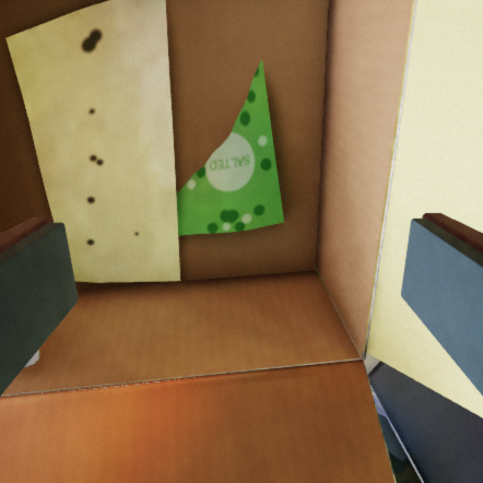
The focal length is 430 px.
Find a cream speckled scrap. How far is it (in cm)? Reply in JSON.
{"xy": [131, 225], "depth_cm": 30.5}
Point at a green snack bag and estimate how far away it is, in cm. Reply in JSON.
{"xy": [228, 205], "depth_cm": 30.6}
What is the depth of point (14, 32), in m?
0.247
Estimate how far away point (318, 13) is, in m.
0.262
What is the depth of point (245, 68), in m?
0.272
